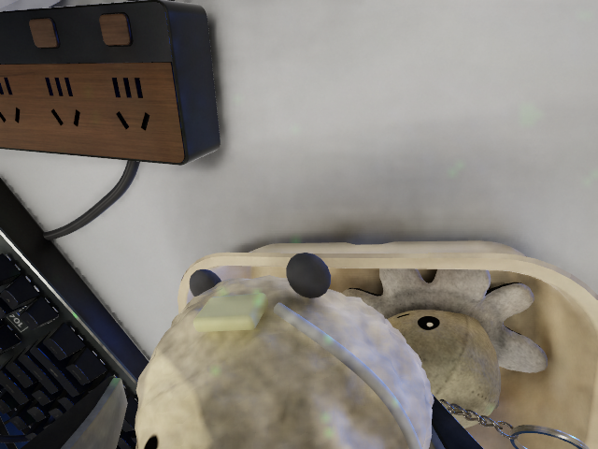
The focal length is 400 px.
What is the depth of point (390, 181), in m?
0.192
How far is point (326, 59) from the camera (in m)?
0.180
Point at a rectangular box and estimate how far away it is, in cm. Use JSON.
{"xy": [110, 75], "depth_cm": 18.0}
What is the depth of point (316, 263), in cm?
7.6
